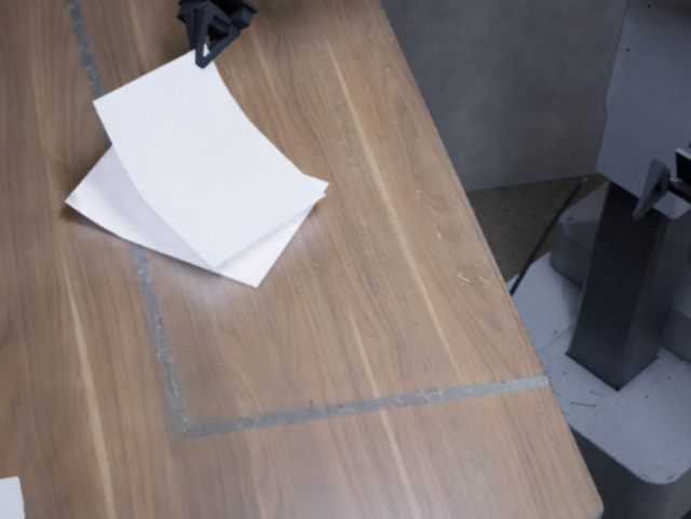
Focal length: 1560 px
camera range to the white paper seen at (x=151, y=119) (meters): 2.09
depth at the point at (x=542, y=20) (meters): 3.23
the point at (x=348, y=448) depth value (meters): 1.87
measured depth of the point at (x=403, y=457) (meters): 1.86
